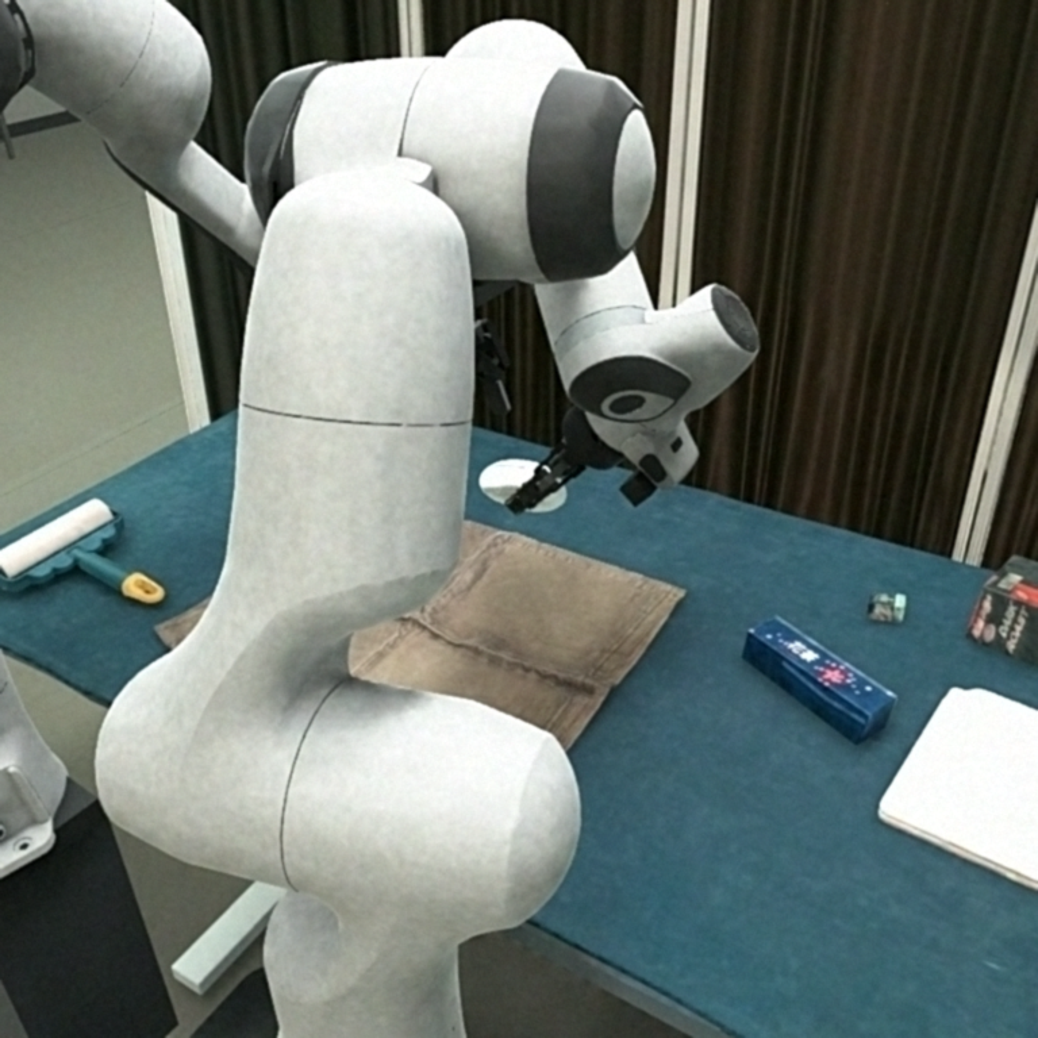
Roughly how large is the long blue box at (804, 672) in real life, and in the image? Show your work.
Real span ≈ 16.8 cm
Edges: (747, 633), (885, 726)
Span in the image = √((885 − 747)² + (726 − 633)²) = 166 px
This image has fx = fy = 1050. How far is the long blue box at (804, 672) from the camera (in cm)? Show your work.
Distance = focal length × real span / span in the image = 1050 × 16.8 / 166 = 106.3 cm
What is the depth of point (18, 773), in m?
0.903
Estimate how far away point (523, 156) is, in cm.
49.1
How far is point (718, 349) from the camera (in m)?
0.905
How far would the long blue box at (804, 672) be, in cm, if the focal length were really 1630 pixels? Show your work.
Distance = focal length × real span / span in the image = 1630 × 16.8 / 166 = 165.0 cm
